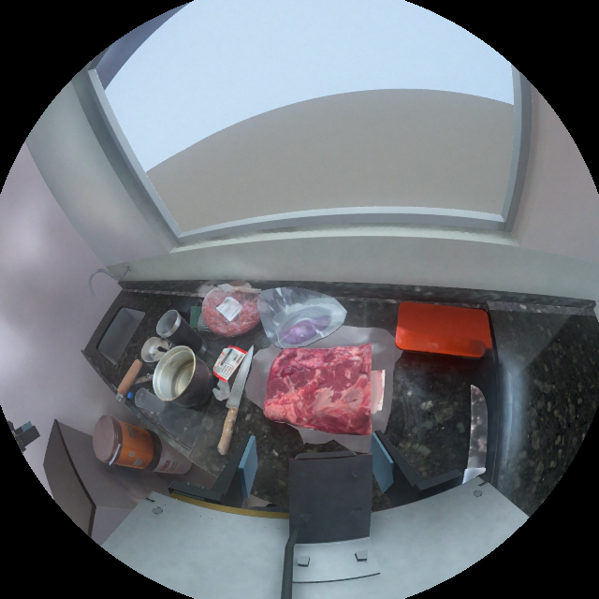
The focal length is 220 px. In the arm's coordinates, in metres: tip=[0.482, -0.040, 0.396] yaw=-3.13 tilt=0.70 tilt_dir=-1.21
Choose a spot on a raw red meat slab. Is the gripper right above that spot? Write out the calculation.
Raw red meat slab: pixel (301, 390)
Going straight down, the gripper lands at: (348, 451)
Offset right in the picture ≈ -0.086 m
Offset up in the picture ≈ 0.140 m
Picture right, in the arm's axes = (cos(yaw), sin(yaw)) = (cos(-3.13), sin(-3.13)) = (-1.000, -0.012)
Picture up, in the arm's axes = (-sin(yaw), cos(yaw)) = (0.012, -1.000)
Move = offset right × picture right + offset up × picture up = -0.086 × (-1.000, -0.012) + 0.140 × (0.012, -1.000) = (0.088, -0.139) m
New position = tip + move = (0.482, -0.040) + (0.088, -0.139) = (0.570, -0.179) m
Length of the move = √(0.088² + (-0.139)²) = 0.165 m
Lined up (within 0.02 m)? 0.165 ≥ 0.02, so no
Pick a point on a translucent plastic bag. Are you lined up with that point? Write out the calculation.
Translucent plastic bag: pixel (298, 328)
Going straight down, the gripper lands at: (348, 451)
Offset right in the picture ≈ -0.095 m
Offset up in the picture ≈ 0.303 m
Picture right, in the arm's axes = (cos(yaw), sin(yaw)) = (cos(-3.13), sin(-3.13)) = (-1.000, -0.012)
Picture up, in the arm's axes = (-sin(yaw), cos(yaw)) = (0.012, -1.000)
Move = offset right × picture right + offset up × picture up = -0.095 × (-1.000, -0.012) + 0.303 × (0.012, -1.000) = (0.099, -0.302) m
New position = tip + move = (0.482, -0.040) + (0.099, -0.302) = (0.581, -0.342) m
Length of the move = √(0.099² + (-0.302)²) = 0.318 m
Lined up (within 0.02 m)? 0.318 ≥ 0.02, so no
